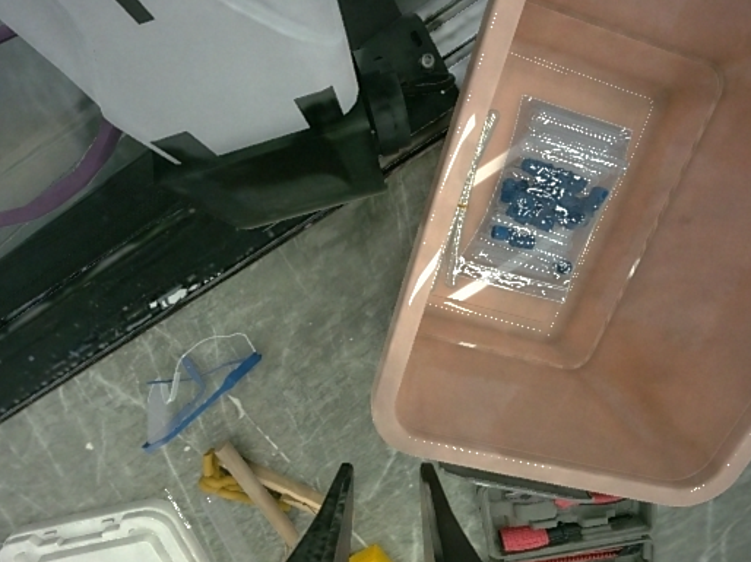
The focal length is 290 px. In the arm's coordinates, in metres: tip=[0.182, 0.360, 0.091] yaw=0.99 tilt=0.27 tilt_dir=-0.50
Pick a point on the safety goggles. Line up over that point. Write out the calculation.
Safety goggles: at (235, 355)
Going straight down, the gripper lands at: (385, 425)
Error right in the picture ≈ -0.142 m
Error up in the picture ≈ -0.039 m, ignoring height (the point only appears above the landing spot because of the viewpoint)
Picture right, in the arm's axes = (cos(yaw), sin(yaw)) = (cos(0.99), sin(0.99)) = (0.549, 0.836)
Picture up, in the arm's axes = (-sin(yaw), cos(yaw)) = (-0.836, 0.549)
Move = error right * picture right + error up * picture up = -0.142 * (0.549, 0.836) + (-0.039) * (-0.836, 0.549) = (-0.045, -0.140) m
New position = tip + move = (0.182, 0.360) + (-0.045, -0.140) = (0.137, 0.220) m
Distance to move = sqrt((-0.045)^2 + (-0.140)^2) = 0.147 m
Lined up before the move (within 0.02 m)? 0.147 >= 0.02, so no
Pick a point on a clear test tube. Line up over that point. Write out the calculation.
Clear test tube: at (228, 536)
Going straight down, the gripper lands at: (385, 425)
Error right in the picture ≈ -0.185 m
Error up in the picture ≈ -0.283 m
Picture right, in the arm's axes = (cos(yaw), sin(yaw)) = (cos(0.99), sin(0.99)) = (0.549, 0.836)
Picture up, in the arm's axes = (-sin(yaw), cos(yaw)) = (-0.836, 0.549)
Move = error right * picture right + error up * picture up = -0.185 * (0.549, 0.836) + (-0.283) * (-0.836, 0.549) = (0.135, -0.310) m
New position = tip + move = (0.182, 0.360) + (0.135, -0.310) = (0.317, 0.050) m
Distance to move = sqrt(0.135^2 + (-0.310)^2) = 0.338 m
Lined up before the move (within 0.02 m)? 0.338 >= 0.02, so no
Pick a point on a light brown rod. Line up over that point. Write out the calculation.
Light brown rod: at (263, 498)
Going straight down, the gripper lands at: (385, 425)
Error right in the picture ≈ -0.134 m
Error up in the picture ≈ -0.216 m
Picture right, in the arm's axes = (cos(yaw), sin(yaw)) = (cos(0.99), sin(0.99)) = (0.549, 0.836)
Picture up, in the arm's axes = (-sin(yaw), cos(yaw)) = (-0.836, 0.549)
Move = error right * picture right + error up * picture up = -0.134 * (0.549, 0.836) + (-0.216) * (-0.836, 0.549) = (0.107, -0.231) m
New position = tip + move = (0.182, 0.360) + (0.107, -0.231) = (0.289, 0.129) m
Distance to move = sqrt(0.107^2 + (-0.231)^2) = 0.255 m
Lined up before the move (within 0.02 m)? 0.255 >= 0.02, so no
